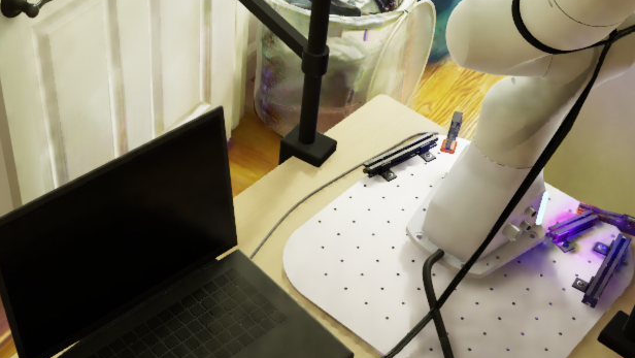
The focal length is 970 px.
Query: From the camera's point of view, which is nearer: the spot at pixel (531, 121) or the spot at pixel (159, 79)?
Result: the spot at pixel (531, 121)
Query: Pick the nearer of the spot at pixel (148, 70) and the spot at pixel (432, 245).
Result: the spot at pixel (432, 245)
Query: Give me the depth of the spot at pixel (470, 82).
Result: 322cm
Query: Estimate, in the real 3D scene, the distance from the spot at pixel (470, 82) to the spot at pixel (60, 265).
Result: 229cm
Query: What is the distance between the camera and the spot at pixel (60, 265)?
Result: 112cm
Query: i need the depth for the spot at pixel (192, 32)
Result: 244cm
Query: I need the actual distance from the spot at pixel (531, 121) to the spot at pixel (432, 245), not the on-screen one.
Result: 24cm
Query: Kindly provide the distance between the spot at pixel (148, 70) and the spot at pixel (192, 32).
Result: 17cm
